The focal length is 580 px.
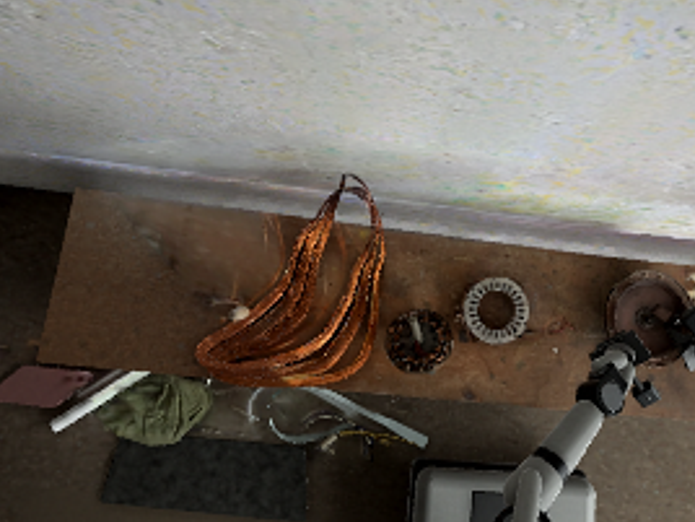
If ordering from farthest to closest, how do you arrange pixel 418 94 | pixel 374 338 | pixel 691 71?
1. pixel 374 338
2. pixel 418 94
3. pixel 691 71

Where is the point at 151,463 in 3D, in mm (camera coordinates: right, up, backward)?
(-509, -537, -1674)

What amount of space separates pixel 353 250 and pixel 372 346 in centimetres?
20.3

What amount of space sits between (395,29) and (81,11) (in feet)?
1.084

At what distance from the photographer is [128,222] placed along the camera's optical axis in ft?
4.086

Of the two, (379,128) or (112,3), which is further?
(379,128)

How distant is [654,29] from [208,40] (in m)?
0.458

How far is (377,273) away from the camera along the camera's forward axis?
1.204 m

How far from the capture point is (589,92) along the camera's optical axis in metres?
0.609

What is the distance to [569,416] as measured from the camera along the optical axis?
3.058 feet

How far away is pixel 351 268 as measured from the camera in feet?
4.021

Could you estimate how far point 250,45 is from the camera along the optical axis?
637mm

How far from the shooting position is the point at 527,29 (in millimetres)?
506

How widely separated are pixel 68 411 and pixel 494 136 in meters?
1.407

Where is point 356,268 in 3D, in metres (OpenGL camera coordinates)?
(0.026, -0.014, -1.211)

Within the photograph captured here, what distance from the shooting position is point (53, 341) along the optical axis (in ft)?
4.015

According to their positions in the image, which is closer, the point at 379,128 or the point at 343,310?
the point at 379,128
